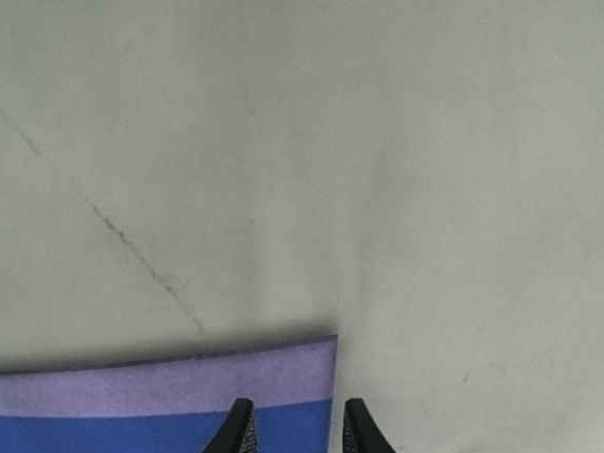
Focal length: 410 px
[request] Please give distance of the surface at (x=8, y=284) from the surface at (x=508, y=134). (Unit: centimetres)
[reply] approx 20.8 cm
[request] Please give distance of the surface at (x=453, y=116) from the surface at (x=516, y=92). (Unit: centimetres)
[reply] approx 2.5 cm
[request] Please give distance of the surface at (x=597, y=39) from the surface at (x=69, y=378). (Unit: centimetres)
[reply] approx 25.7 cm
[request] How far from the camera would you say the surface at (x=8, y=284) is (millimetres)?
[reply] Somewhere near 145 mm.
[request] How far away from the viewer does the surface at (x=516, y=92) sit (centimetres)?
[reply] Roughly 11.9 cm.
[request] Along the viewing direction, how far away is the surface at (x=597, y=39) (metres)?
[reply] 0.111 m, roughly.
